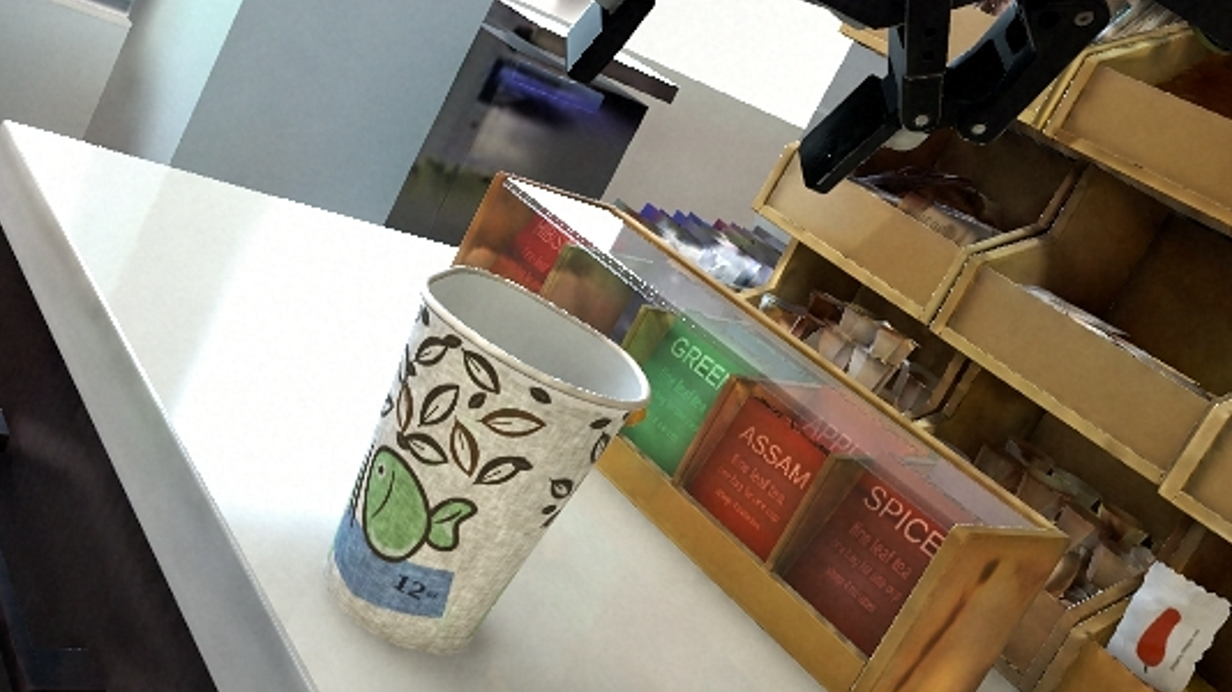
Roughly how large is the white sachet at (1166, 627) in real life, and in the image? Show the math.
True size ≈ 5.4 cm
Opposite edges: (1138, 675), (1194, 582)
Apparent size = √((1194 − 1138)² + (675 − 582)²) = 109 px
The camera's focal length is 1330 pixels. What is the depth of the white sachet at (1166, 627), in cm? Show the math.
Distance = focal length × true size / apparent size = 1330 × 5.4 / 109 = 65.9 cm
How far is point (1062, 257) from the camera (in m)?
0.807
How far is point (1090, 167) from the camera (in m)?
0.791
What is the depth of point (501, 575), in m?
0.454
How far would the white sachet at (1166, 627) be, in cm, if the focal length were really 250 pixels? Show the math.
Distance = focal length × true size / apparent size = 250 × 5.4 / 109 = 12.4 cm
